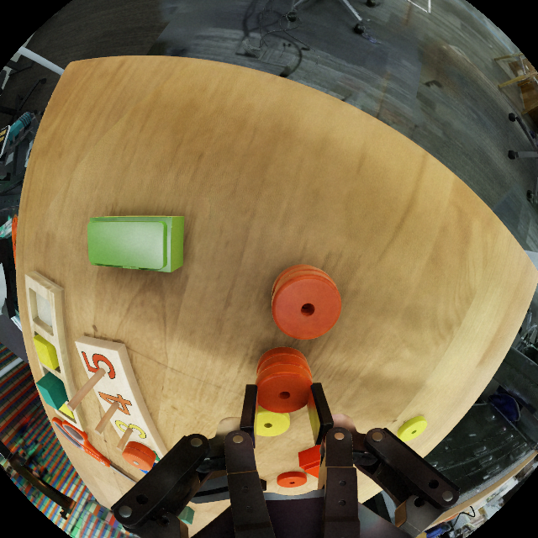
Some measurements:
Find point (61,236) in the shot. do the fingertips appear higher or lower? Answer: Lower.
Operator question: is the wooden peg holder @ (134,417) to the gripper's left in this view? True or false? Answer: True.
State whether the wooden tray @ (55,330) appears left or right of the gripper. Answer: left
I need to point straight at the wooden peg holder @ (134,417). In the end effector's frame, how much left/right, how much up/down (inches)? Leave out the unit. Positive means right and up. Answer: (-5.5, -2.8)
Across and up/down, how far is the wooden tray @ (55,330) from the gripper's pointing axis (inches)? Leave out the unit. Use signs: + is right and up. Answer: (-8.1, 0.7)
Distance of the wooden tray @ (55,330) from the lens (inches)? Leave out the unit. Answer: 5.5
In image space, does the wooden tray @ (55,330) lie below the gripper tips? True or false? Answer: False.
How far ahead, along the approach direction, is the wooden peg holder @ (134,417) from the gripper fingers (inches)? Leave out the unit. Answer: 0.6
